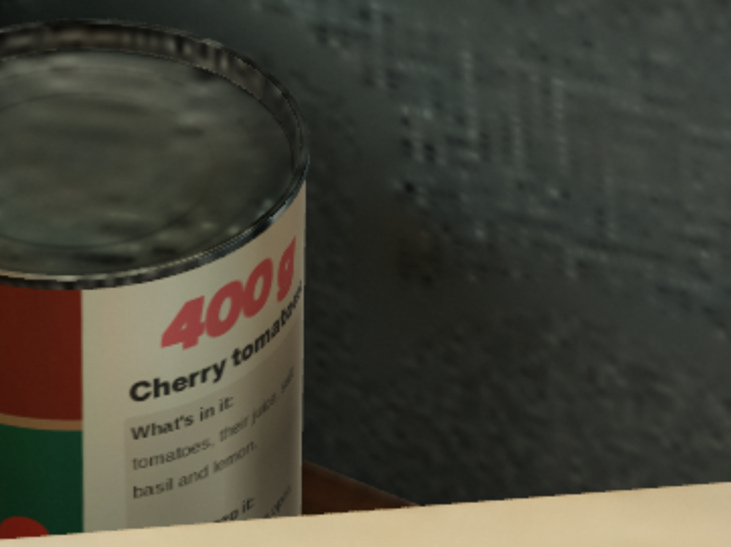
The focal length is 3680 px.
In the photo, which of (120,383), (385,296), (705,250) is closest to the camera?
(120,383)

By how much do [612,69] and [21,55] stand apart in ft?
0.275

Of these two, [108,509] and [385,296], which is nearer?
[108,509]

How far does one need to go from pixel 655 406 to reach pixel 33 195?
10.0 centimetres

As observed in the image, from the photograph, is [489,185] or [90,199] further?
[489,185]

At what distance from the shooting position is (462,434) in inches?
21.92

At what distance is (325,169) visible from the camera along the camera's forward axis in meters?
0.544

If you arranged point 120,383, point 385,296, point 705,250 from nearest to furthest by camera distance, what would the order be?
point 120,383, point 705,250, point 385,296

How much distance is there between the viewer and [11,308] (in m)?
0.474

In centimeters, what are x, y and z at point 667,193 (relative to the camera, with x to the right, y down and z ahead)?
(4.2, -1.1, 51.1)

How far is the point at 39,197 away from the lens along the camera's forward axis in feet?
1.614

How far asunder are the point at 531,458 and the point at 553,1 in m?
0.081

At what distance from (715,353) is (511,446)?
0.044 m

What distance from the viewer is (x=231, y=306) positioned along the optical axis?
1.587 ft

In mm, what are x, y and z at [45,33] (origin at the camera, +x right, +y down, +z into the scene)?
(-45, -34, 519)

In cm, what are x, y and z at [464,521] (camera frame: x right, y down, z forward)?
(1.1, 2.7, 40.4)

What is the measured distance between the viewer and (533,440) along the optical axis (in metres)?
0.549

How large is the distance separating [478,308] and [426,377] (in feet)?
0.061

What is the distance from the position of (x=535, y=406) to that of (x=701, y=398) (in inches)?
1.16

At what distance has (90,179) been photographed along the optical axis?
49.6 centimetres

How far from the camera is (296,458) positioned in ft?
1.704

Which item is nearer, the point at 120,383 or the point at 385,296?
the point at 120,383

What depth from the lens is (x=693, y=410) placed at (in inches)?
20.83
